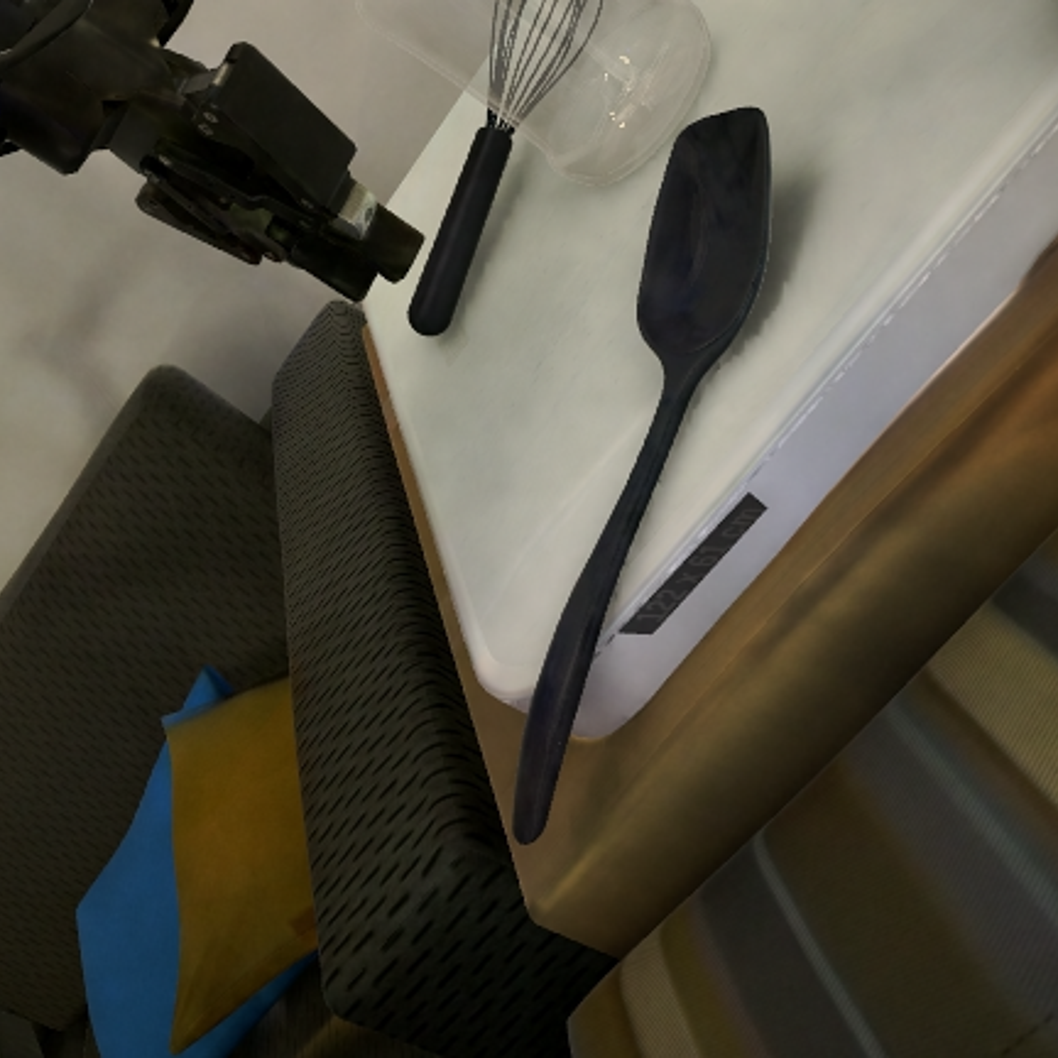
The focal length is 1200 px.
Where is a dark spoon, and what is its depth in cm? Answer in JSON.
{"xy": [679, 322], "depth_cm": 41.5}
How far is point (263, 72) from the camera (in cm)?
40.8
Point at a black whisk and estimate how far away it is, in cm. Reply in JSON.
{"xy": [456, 263], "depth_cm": 63.8}
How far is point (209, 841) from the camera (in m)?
0.834
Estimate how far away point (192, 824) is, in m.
0.859
